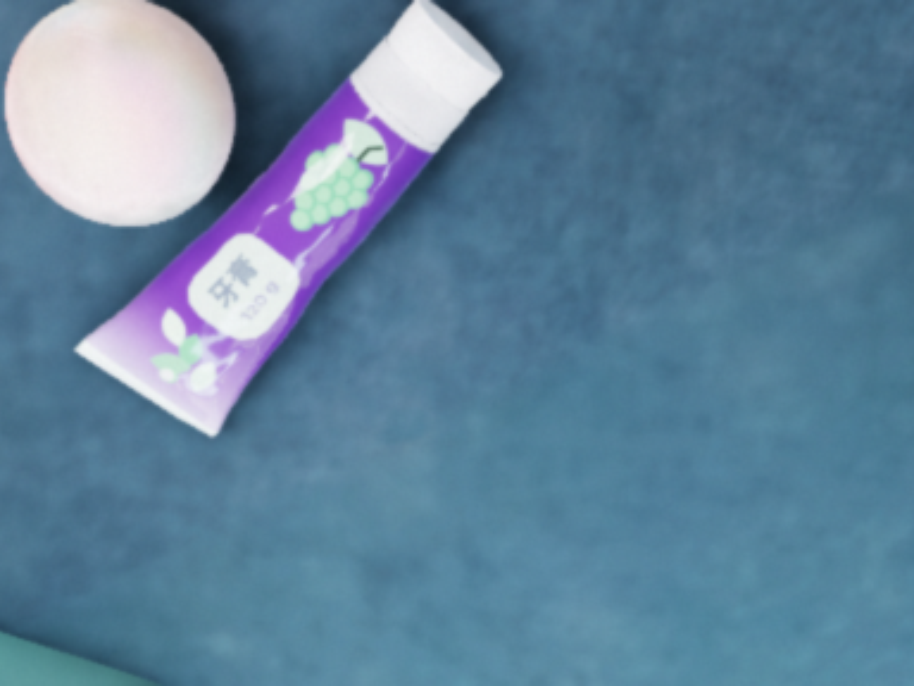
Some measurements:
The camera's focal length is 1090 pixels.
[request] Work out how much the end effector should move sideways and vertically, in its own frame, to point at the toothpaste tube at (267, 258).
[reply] left: 7.1 cm, down: 5.7 cm
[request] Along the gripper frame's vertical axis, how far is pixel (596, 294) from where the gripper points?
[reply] down: 7.7 cm
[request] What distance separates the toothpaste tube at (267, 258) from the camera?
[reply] 33.2 cm
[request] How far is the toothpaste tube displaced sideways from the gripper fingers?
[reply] left: 7.1 cm
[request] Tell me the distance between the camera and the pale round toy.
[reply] 28.1 cm
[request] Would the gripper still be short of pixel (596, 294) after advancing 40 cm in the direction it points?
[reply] no
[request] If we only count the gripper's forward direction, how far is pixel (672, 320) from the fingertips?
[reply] 27.9 cm
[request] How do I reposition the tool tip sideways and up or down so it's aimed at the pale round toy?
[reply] left: 10.6 cm, up: 0.1 cm
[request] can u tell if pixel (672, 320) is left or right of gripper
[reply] right
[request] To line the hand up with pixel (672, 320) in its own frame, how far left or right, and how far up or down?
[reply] right: 5.9 cm, down: 8.6 cm
